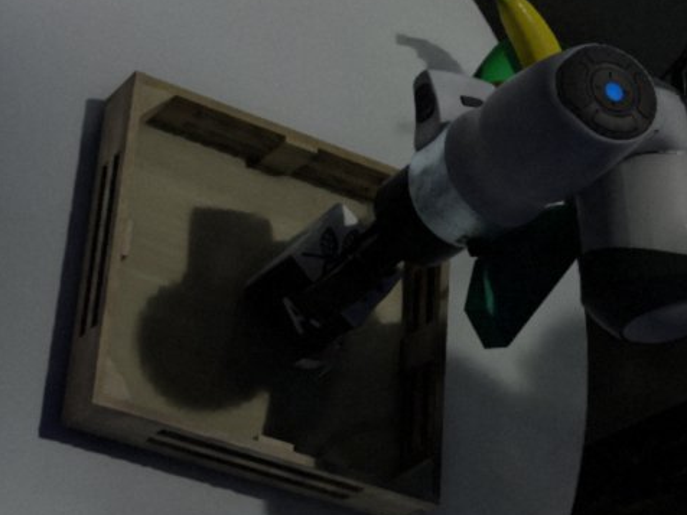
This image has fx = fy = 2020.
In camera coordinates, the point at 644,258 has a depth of 134 centimetres.
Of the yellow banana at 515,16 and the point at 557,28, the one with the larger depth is the point at 557,28.
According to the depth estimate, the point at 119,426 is 146 centimetres from the camera.
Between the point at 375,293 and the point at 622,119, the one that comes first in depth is the point at 622,119.
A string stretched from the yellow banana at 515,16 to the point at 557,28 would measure 132 centimetres.
